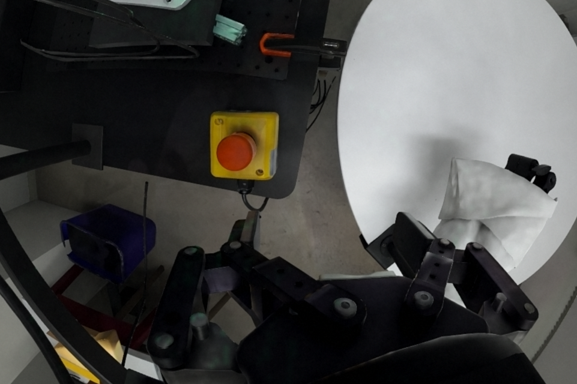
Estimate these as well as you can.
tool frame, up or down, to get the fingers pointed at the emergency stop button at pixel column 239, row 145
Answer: up
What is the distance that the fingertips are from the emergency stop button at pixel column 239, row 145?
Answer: 12.6 centimeters
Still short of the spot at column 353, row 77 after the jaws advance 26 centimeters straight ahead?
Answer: yes
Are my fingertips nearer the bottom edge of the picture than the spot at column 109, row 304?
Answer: no
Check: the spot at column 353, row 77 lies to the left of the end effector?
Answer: no
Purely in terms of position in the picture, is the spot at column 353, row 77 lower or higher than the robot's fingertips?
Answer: higher
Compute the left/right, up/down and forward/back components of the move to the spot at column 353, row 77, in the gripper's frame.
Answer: right 10.7 centimeters, then up 11.5 centimeters, then forward 34.7 centimeters
